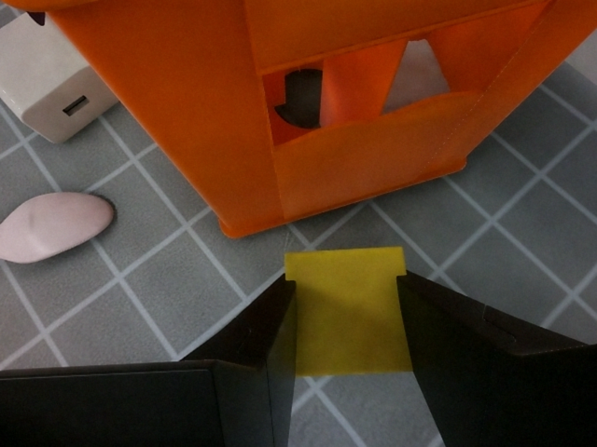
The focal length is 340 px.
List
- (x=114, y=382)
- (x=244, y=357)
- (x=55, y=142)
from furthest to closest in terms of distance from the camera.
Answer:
(x=55, y=142), (x=244, y=357), (x=114, y=382)

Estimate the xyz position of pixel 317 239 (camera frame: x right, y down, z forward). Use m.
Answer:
(0.009, 0.008, 0.167)

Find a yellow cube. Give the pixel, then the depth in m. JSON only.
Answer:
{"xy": [330, 328], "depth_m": 0.094}

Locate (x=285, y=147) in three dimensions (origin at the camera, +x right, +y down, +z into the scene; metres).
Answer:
(-0.004, -0.022, 0.101)

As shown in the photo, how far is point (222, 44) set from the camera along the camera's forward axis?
0.062 meters

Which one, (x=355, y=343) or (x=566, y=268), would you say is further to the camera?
(x=566, y=268)

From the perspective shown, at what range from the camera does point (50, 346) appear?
0.502ft

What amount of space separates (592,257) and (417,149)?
0.360ft

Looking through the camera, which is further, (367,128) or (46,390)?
(367,128)

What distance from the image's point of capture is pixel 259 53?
65mm

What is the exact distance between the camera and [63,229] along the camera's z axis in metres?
0.157

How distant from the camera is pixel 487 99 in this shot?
11.5cm

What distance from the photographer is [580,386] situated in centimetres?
4.2

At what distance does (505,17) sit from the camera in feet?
0.405

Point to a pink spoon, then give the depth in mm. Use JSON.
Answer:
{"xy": [48, 227], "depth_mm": 155}

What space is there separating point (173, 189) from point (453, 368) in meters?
0.149

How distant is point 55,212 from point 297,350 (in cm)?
13.5

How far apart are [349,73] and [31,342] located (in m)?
0.176

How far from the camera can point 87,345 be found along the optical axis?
153mm
